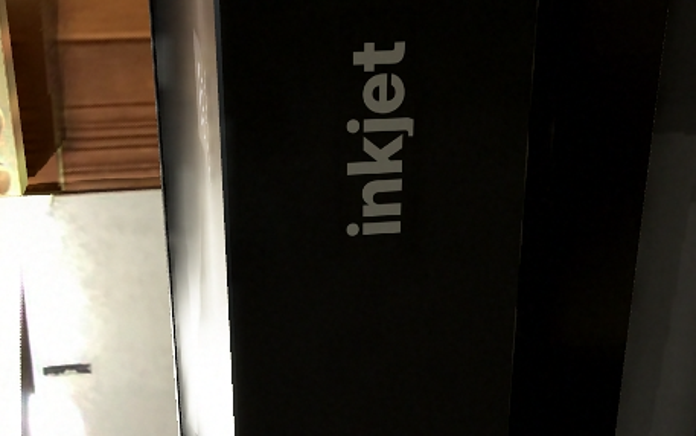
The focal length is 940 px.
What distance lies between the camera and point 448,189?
17.5cm

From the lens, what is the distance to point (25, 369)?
2.440ft

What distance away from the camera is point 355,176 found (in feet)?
0.561

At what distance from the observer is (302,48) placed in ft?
0.530

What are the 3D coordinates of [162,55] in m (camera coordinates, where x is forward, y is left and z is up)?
(0.251, 0.050, 0.043)

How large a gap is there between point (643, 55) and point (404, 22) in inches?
2.15

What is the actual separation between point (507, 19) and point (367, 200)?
41mm

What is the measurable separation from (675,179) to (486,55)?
0.194 feet

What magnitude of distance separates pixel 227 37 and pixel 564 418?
0.118 metres

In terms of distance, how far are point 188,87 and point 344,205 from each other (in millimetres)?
81

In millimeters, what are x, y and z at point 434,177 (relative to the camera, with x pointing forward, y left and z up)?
(174, -16, 7)

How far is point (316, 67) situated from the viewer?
0.535 feet

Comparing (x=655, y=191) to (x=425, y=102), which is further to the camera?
(x=655, y=191)

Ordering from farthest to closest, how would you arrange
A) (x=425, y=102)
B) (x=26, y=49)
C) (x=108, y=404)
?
1. (x=108, y=404)
2. (x=26, y=49)
3. (x=425, y=102)

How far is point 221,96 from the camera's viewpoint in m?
0.163

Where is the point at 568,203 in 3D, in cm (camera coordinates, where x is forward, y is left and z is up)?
(19.7, -4.6, 0.3)

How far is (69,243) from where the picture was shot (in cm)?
71.4

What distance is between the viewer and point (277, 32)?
0.525 ft

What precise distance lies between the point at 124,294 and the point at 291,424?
57.3 centimetres

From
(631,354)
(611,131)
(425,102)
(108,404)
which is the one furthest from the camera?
(108,404)

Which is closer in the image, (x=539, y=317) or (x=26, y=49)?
(x=539, y=317)

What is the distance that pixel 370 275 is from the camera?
0.587 ft

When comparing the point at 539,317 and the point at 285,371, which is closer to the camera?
the point at 285,371
